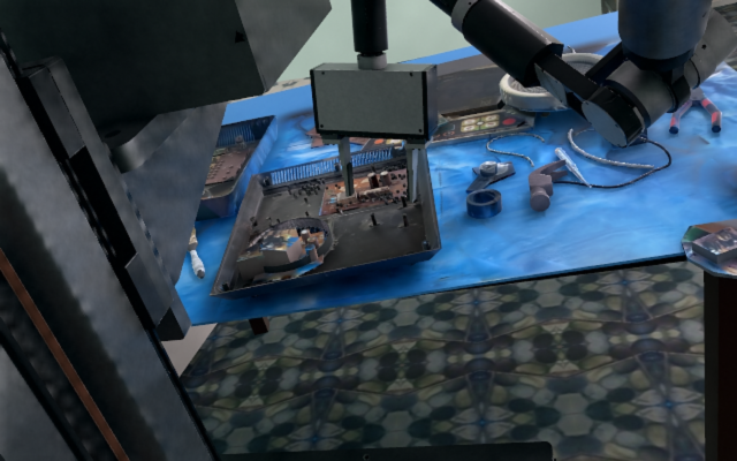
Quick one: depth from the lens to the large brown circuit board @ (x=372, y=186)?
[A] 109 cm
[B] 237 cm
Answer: [A] 109 cm
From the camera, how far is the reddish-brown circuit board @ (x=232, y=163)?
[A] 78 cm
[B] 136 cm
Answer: [B] 136 cm
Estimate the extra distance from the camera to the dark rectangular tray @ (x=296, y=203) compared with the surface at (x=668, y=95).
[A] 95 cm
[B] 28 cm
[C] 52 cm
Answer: [C] 52 cm
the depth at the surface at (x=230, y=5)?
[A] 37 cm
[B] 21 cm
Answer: [A] 37 cm
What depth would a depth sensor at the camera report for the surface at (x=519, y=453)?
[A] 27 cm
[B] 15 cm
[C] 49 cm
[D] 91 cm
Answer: [D] 91 cm
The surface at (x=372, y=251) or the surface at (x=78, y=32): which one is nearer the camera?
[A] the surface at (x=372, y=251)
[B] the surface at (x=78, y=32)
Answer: [B] the surface at (x=78, y=32)
